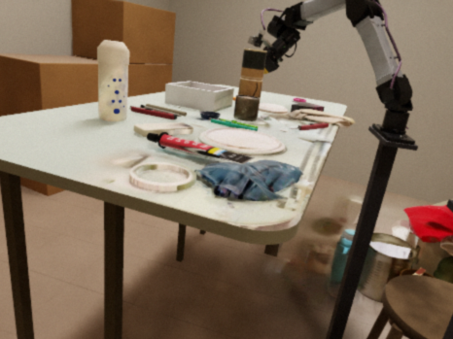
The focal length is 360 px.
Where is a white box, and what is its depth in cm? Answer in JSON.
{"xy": [202, 98], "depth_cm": 104.2}
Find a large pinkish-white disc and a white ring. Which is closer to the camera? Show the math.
Large pinkish-white disc: at (250, 137), depth ≈ 77.5 cm
White ring: at (137, 179), depth ≈ 47.8 cm
Depths: 47.8 < 77.5
Answer: white ring
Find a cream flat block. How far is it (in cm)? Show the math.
Position in the image: (184, 128)
Edges: (134, 130), (193, 128)
Apparent size = √((193 - 134)² + (130 - 128)²) = 59 px
Actual size ≈ 12.5 cm
Distance from the camera = focal length × actual size / apparent size = 360 × 12.5 / 59 = 76.3 cm
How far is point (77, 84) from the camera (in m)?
2.211
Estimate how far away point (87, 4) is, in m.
2.520
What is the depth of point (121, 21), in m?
2.420
